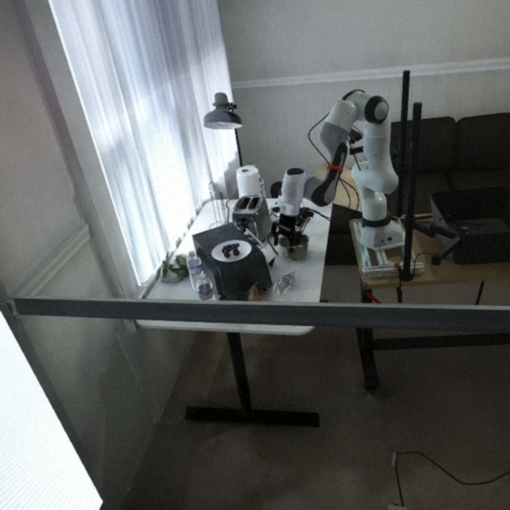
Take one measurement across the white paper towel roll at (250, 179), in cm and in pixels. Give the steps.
Real span ~ 12.0 cm
Opposite edges: (237, 181), (258, 179)
Span in the image = sqrt((258 - 237)**2 + (181 - 179)**2) = 21 px
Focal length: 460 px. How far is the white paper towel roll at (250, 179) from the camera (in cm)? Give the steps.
Depth = focal length * real span / span in the image = 460 * 12.0 / 21 = 262.9 cm
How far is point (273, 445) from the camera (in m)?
2.25
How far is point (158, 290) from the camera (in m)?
2.18
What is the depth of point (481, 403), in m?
2.31
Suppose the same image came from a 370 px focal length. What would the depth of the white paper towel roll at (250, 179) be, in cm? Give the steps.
Depth = focal length * real span / span in the image = 370 * 12.0 / 21 = 211.4 cm
